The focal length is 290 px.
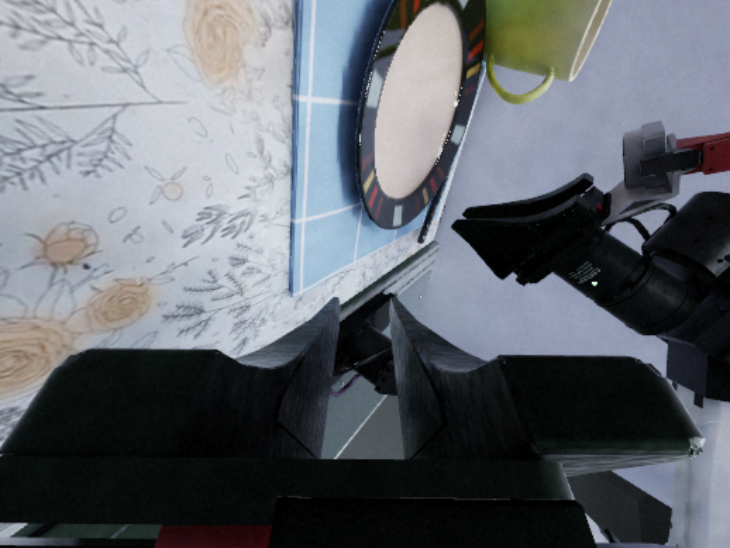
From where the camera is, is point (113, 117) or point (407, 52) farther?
point (407, 52)

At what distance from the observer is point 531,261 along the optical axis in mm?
298

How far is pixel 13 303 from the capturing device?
0.392 feet

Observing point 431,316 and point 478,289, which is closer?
point 478,289

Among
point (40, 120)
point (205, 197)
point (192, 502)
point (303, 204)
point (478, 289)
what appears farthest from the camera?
point (478, 289)

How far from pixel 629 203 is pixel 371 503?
0.970ft

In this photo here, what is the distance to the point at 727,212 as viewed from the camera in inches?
9.20

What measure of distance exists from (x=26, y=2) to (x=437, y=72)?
0.275 meters

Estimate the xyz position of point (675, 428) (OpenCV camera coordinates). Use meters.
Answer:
(0.032, 0.016, 0.030)

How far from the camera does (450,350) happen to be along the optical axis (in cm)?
8.2

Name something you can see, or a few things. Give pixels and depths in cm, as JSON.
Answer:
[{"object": "beige plate", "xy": [436, 9], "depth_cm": 23.0}, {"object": "yellow green mug", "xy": [544, 27], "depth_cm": 26.4}]

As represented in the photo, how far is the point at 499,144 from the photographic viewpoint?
47.4cm

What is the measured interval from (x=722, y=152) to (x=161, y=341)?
1.210 feet

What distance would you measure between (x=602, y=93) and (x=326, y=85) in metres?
0.407

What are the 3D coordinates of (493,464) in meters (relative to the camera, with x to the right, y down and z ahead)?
(0.013, 0.018, 0.028)

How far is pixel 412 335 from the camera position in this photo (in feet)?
0.309

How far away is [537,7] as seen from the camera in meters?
0.263

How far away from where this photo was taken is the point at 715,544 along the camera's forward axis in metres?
0.227
